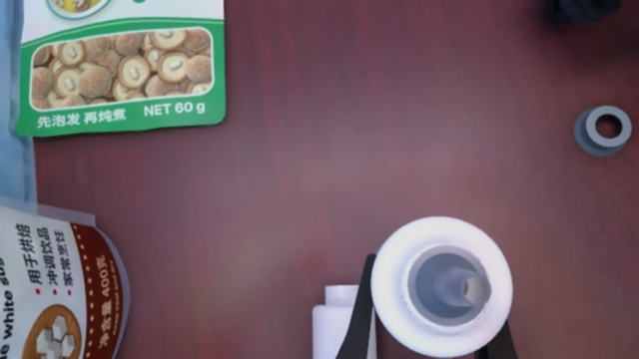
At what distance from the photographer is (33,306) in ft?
1.007

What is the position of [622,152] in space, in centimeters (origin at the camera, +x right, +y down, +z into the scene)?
(22.4, -2.0, 38.6)

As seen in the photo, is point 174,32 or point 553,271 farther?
point 174,32

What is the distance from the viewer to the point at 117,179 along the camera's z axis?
42.9 centimetres

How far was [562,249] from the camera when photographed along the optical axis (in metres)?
0.378

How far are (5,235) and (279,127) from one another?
20.4 cm

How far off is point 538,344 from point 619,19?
0.840 feet

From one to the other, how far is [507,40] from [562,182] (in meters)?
0.120

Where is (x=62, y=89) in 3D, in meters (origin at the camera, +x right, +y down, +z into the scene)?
(-0.216, -0.076, 0.438)

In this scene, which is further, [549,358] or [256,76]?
[256,76]

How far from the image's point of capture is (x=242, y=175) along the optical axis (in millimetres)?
417

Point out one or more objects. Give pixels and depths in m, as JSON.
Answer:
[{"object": "white syringe barrel", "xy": [407, 327], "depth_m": 0.159}, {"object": "gray ring coupler", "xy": [586, 123], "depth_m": 0.378}]

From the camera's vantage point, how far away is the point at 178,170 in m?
0.424

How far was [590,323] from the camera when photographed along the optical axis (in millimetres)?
367

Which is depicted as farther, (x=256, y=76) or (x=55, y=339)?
(x=256, y=76)

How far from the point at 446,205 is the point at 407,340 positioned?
0.246 m

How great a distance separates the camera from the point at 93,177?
0.432 m

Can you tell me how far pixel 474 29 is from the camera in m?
0.417
